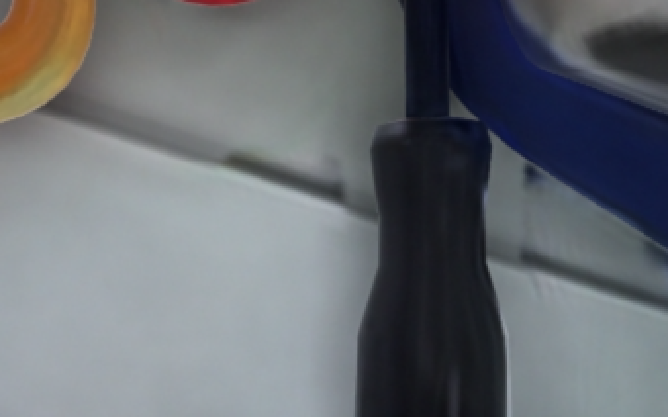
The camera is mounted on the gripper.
distance from camera to the point at (392, 347): 0.106 metres
the point at (510, 40) camera depth: 0.112 metres
distance from camera to the point at (467, 341): 0.105 metres
Euclidean the point at (426, 263)–the point at (510, 40): 0.034 metres
